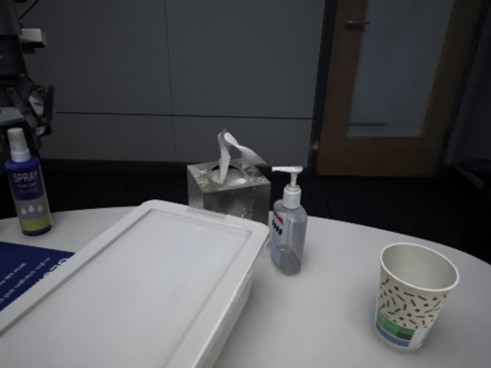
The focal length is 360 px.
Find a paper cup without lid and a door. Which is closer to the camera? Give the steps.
Paper cup without lid: at (413, 266), depth ≈ 47.1 cm
Door: at (353, 22), depth ≈ 207.0 cm
Comparison: 47.1 < 207.0
Closer: paper cup without lid
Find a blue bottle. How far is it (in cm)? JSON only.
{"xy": [34, 218], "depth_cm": 63.4}
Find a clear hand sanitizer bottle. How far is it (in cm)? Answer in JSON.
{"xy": [287, 241], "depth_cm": 54.3}
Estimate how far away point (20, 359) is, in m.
0.305
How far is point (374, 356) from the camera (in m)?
0.444
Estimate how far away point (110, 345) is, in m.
0.320
